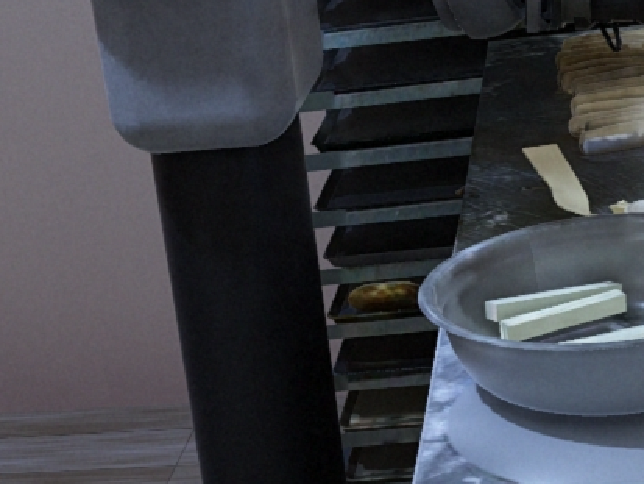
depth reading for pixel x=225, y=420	150 cm.
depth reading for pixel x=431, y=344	241 cm.
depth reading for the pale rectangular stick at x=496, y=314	120 cm.
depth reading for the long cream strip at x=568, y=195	144 cm.
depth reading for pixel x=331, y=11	234 cm.
